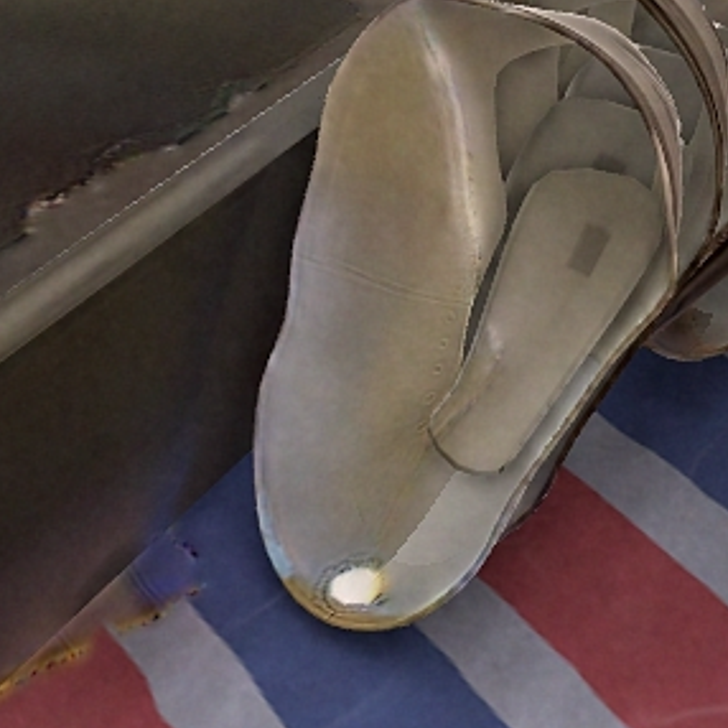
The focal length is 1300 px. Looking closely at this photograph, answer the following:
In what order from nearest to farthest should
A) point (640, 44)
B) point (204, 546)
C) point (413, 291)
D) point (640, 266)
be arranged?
point (640, 266)
point (413, 291)
point (204, 546)
point (640, 44)

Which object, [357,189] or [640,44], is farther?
[640,44]

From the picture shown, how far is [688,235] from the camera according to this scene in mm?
517

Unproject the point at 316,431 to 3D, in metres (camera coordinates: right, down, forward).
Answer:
(-0.019, 0.028, 0.539)

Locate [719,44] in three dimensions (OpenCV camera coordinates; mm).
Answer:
(140, -126, 500)

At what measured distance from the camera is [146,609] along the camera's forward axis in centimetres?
53.5

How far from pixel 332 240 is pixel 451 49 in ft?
0.292

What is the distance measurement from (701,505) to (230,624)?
205mm

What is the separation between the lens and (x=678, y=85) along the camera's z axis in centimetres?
56.9

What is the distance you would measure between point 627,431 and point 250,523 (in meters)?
0.175

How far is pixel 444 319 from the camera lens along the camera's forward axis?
53.6 centimetres

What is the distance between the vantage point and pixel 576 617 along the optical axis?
0.520 metres

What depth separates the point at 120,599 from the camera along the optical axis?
21.22 inches

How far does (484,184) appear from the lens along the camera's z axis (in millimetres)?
537

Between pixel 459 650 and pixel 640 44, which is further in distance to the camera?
pixel 640 44

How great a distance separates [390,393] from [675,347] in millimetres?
133

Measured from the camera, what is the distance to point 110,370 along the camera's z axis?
0.478m

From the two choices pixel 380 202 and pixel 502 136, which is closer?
pixel 380 202

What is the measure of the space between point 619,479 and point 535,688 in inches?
4.43

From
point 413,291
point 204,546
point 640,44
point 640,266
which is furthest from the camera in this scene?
point 640,44

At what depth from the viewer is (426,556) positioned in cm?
52.4

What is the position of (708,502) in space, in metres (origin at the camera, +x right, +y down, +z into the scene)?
(0.149, 0.060, 0.558)

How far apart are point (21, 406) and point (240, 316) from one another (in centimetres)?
11.3
